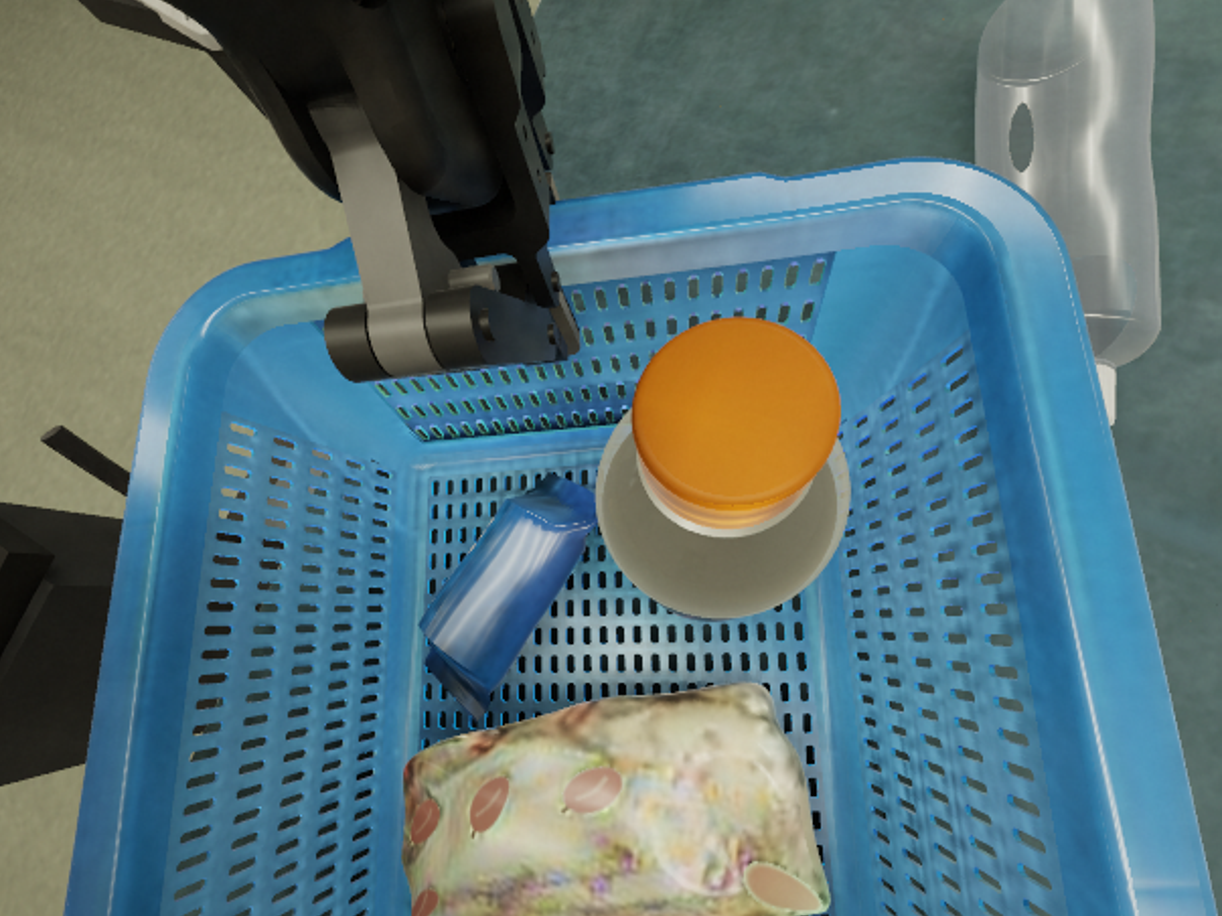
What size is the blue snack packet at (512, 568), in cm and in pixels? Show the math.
Real span ≈ 10.6 cm
Edge pixels: (441, 683), (568, 480)
Apparent span = √((568 - 441)² + (683 - 480)²) = 239 px
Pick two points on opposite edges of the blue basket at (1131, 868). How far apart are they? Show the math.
Real span ≈ 26.5 cm
Edge pixels: (105, 631), (1156, 631)
Apparent span = 1156 - 105 = 1051 px
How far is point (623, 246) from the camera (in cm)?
14.7
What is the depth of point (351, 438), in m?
0.225
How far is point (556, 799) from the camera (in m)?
0.183
